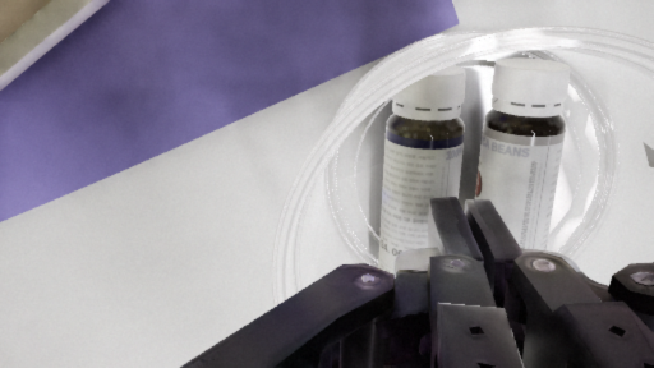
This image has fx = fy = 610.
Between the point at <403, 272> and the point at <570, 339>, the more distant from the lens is the point at <403, 272>.
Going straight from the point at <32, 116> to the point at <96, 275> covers 63 millimeters.
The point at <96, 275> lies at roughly 231 millimeters from the camera.
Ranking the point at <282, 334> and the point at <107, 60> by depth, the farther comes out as the point at <107, 60>.
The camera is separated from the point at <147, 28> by 196 millimeters.
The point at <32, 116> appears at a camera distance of 208 millimeters.
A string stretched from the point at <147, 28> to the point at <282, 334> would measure 129 millimeters.
